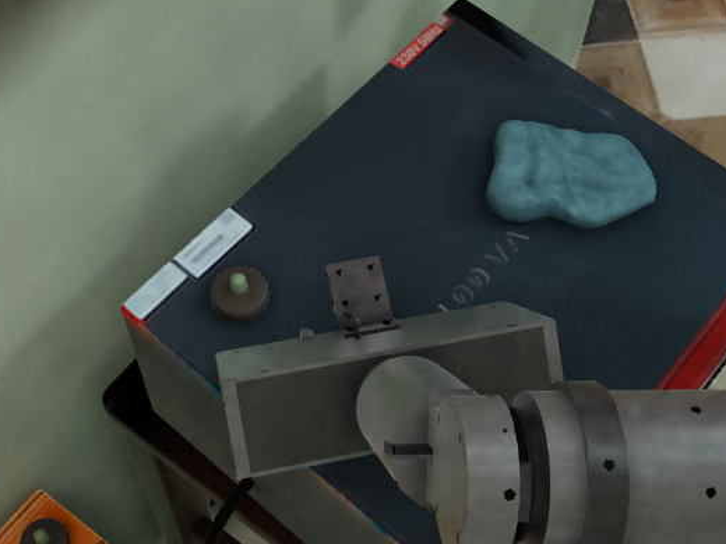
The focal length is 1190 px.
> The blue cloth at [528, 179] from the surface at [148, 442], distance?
34.1 centimeters.
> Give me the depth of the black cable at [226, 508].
78.6 centimeters.
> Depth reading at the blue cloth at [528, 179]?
75.0 centimeters.
